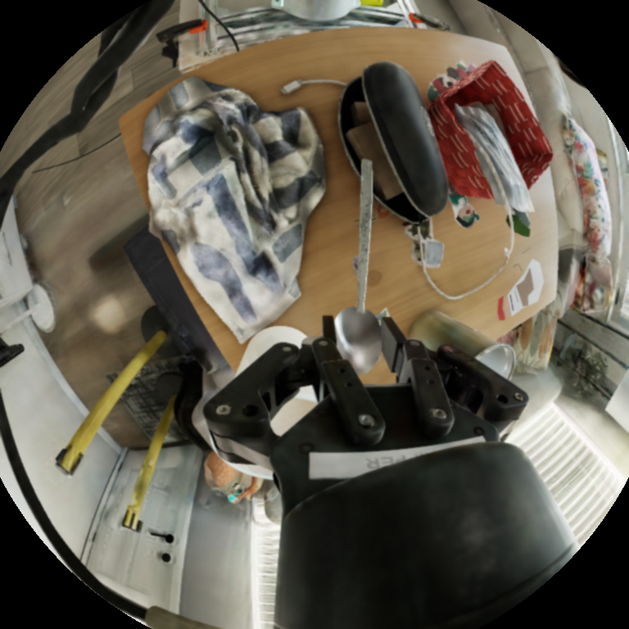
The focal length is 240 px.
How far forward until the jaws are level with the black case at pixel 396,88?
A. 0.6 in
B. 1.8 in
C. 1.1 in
C
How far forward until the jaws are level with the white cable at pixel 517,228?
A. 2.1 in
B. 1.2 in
B
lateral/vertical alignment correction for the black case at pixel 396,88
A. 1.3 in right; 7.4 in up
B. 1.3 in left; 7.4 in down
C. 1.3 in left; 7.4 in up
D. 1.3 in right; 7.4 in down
A
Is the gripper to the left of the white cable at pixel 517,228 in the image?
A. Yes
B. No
A
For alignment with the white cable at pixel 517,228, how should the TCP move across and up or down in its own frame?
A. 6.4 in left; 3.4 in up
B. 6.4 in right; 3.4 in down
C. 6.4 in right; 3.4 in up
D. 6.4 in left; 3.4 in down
C
